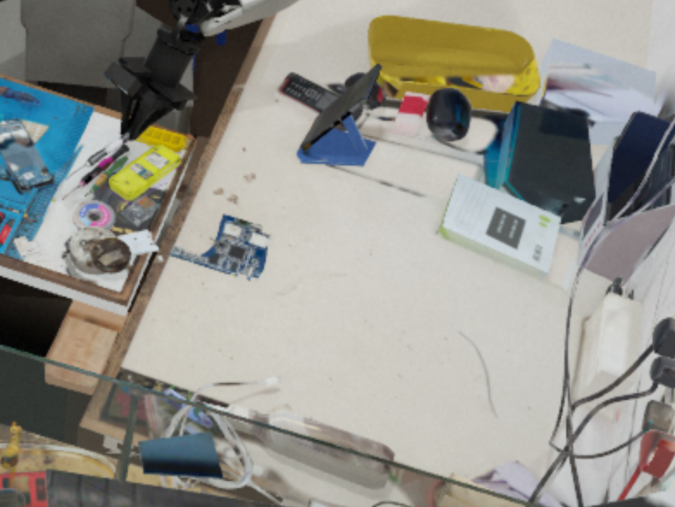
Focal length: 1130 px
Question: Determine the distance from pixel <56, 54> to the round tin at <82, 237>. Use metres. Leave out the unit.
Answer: 0.52

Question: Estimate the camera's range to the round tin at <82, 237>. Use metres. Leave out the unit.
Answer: 1.50

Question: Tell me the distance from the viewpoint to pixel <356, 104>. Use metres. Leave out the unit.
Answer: 1.59

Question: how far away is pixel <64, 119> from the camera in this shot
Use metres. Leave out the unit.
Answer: 1.65

